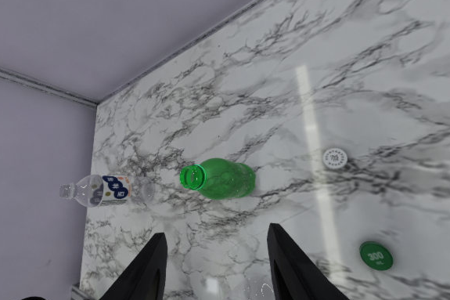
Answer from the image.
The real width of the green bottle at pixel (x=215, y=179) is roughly 0.059m.
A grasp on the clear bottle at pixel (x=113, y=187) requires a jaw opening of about 0.065m.
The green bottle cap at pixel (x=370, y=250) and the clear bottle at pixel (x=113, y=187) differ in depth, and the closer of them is the green bottle cap.
